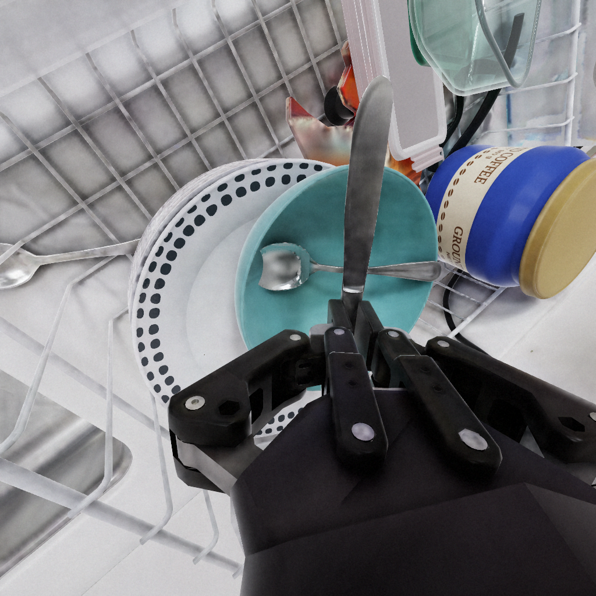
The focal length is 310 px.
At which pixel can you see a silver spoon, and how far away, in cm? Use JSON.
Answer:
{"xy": [283, 272], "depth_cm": 26.4}

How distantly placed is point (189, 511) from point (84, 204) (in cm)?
39.8

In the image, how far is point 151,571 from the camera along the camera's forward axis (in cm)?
37.6

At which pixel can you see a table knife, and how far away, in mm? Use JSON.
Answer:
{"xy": [361, 218], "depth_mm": 149}

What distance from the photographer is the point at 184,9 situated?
0.784ft

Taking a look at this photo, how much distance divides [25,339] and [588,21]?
591mm

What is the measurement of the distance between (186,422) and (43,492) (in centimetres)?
10.2

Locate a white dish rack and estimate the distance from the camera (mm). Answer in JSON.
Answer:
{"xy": [47, 31], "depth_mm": 150}

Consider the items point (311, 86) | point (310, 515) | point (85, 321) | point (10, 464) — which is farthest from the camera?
point (311, 86)

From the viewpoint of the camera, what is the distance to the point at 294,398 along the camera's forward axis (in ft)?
0.40

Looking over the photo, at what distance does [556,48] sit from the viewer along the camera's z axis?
14.25 inches

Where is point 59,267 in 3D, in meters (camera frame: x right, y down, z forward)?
(-0.202, -0.026, 0.259)

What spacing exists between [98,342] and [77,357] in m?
0.02

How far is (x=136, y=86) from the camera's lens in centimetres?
24.2

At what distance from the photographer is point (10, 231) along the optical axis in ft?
0.78

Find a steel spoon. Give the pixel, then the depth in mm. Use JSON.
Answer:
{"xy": [25, 266], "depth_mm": 244}

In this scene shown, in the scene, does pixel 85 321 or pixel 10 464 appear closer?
pixel 10 464

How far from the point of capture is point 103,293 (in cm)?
28.2

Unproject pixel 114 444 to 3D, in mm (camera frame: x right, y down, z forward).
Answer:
(-238, 191, 400)

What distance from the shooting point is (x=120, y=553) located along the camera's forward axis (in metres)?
0.40

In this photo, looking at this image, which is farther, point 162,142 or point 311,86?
point 311,86
